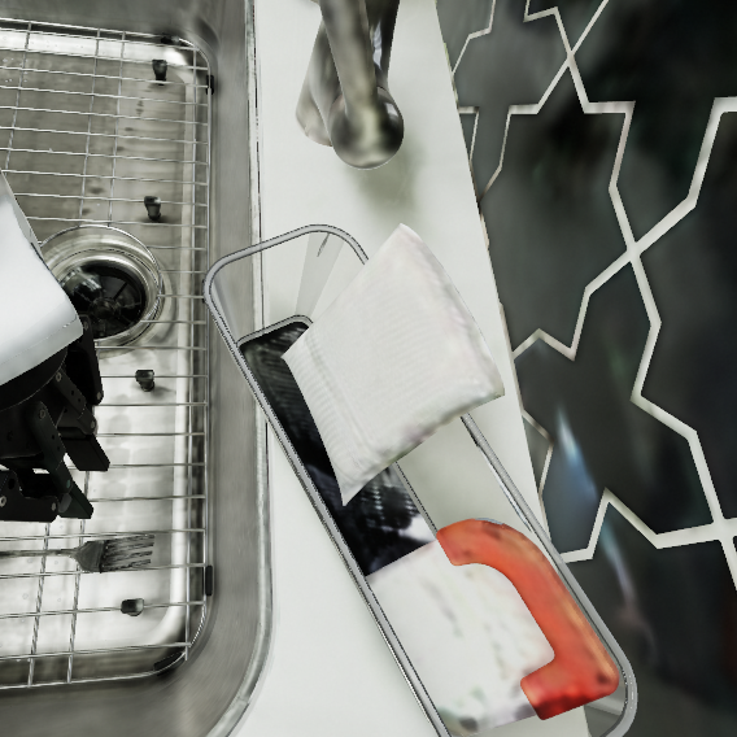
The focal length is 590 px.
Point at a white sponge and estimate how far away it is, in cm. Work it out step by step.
Location: (389, 349)
Edge pixels: (333, 299), (429, 438)
Span in the image = √((429 − 333)² + (438 − 299)²) = 169 px
Actual span ≈ 6.9 cm
Depth = focal length × actual span ÷ span in the image = 590 × 6.9 ÷ 169 = 24.1 cm
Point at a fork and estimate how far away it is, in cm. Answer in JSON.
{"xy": [86, 553], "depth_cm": 45.8}
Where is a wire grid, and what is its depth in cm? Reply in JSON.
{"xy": [168, 40], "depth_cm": 68.8}
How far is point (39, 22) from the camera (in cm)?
66.3
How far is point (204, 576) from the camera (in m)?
0.47
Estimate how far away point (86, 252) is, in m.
0.60
